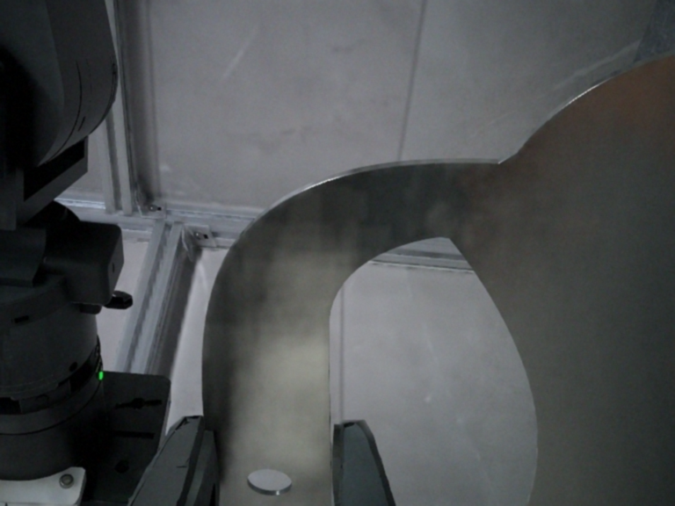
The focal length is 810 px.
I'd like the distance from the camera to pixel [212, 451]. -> It's 4.7 in away.
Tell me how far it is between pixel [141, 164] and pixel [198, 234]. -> Estimated: 3.7 in.
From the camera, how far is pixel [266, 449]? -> 4.9 in.
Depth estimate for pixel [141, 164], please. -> About 33.8 in from the camera.
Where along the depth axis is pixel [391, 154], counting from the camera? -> The depth is 33.3 in.
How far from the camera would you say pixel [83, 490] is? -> 12.5 in.
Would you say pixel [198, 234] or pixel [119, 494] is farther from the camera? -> Pixel [198, 234] is the farther one.
